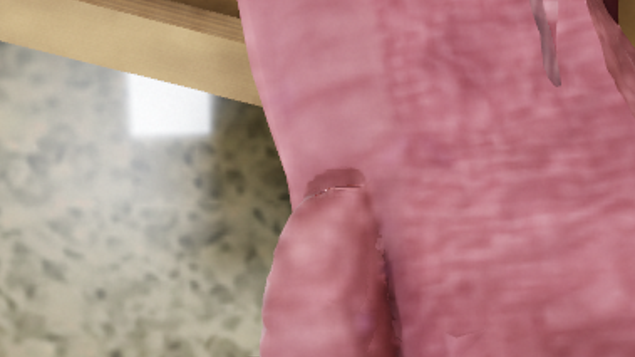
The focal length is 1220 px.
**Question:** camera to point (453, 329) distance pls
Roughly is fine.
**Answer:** approximately 11 cm

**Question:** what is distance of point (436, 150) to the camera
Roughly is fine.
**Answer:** approximately 12 cm

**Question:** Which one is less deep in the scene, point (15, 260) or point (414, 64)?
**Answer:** point (414, 64)

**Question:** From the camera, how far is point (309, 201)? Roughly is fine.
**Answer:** approximately 12 cm

